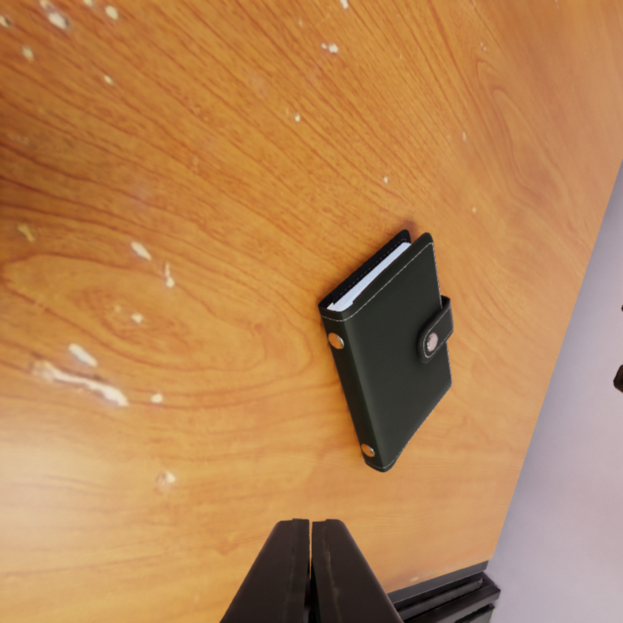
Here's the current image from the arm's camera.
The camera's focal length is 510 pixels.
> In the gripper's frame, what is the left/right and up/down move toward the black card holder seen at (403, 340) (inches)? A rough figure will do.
Move the gripper 2 inches to the right and 1 inch down.
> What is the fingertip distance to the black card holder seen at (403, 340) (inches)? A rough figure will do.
Approximately 7 inches.
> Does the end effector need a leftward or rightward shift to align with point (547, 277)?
Right, judging by the image.
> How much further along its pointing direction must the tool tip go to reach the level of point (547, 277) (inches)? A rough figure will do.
14 inches more.
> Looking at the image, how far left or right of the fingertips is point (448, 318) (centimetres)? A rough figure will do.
8 centimetres to the right.
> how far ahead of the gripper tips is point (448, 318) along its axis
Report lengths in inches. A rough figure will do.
Point (448, 318) is 7 inches ahead.
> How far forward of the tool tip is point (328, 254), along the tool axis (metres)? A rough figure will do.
Something like 0.14 metres.
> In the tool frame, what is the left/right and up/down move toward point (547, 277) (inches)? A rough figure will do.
To line the gripper up with point (547, 277) in its own frame, it should move 8 inches to the right and 2 inches down.
